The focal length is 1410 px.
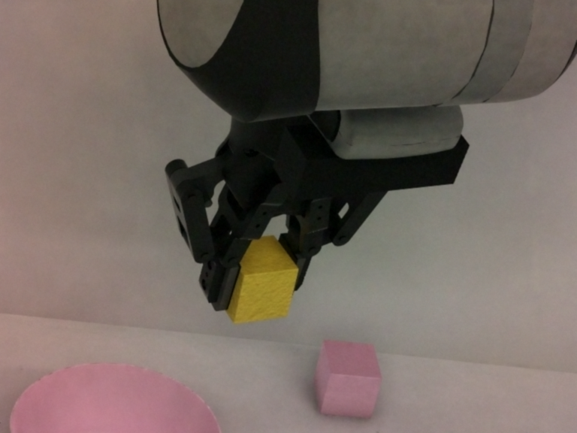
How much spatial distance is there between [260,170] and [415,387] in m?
0.279

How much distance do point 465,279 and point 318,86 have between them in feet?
1.466

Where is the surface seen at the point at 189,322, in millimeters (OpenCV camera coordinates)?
(-67, 72, 955)

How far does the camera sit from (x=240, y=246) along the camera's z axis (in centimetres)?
76.9

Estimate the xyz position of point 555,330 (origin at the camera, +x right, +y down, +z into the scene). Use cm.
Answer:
(18.7, 8.0, 98.6)

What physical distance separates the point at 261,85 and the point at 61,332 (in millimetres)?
448

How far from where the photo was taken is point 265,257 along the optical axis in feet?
2.623

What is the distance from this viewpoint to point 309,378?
3.084ft

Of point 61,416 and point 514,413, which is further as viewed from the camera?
point 514,413

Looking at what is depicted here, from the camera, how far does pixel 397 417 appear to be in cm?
92.3

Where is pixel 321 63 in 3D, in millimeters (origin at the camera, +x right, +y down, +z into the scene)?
(12, -57, 525)

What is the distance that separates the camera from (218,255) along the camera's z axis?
0.775 metres

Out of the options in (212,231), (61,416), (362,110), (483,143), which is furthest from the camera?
(483,143)

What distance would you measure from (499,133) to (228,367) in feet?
0.771

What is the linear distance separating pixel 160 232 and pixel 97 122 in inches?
3.54

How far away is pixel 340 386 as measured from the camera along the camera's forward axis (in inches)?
35.35

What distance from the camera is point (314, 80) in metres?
0.528

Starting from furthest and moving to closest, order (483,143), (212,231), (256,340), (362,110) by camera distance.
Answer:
(256,340), (483,143), (212,231), (362,110)

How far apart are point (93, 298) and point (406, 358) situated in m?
0.221

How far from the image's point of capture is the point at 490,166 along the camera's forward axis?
0.908 meters

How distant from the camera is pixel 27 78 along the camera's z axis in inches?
33.32

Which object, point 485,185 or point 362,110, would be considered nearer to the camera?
point 362,110

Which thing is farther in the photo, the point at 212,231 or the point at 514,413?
the point at 514,413
